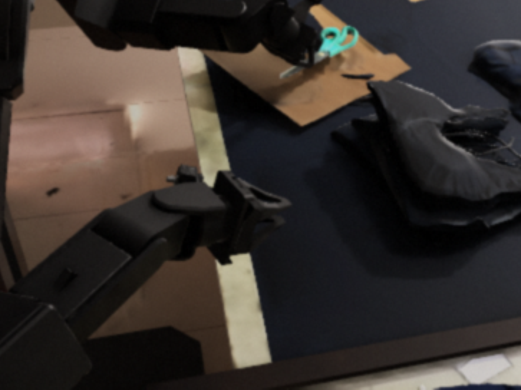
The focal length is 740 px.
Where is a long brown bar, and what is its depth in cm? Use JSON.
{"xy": [382, 357], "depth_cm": 92.5}
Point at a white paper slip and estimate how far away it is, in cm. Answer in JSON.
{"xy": [478, 370], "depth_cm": 92.6}
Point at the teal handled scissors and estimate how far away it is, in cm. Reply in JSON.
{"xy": [327, 48], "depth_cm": 141.5}
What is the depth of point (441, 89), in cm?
143.0
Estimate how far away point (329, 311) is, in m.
0.99
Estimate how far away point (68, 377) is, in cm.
66.7
